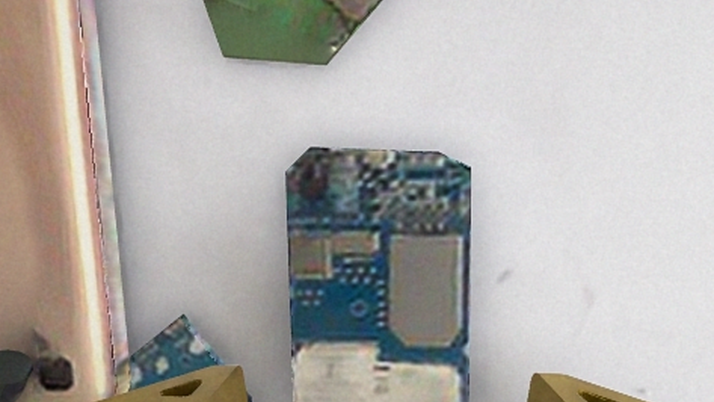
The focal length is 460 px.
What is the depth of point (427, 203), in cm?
11.2
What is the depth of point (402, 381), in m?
0.117
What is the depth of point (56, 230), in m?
0.114
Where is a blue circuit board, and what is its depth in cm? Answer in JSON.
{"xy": [357, 241], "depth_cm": 11.5}
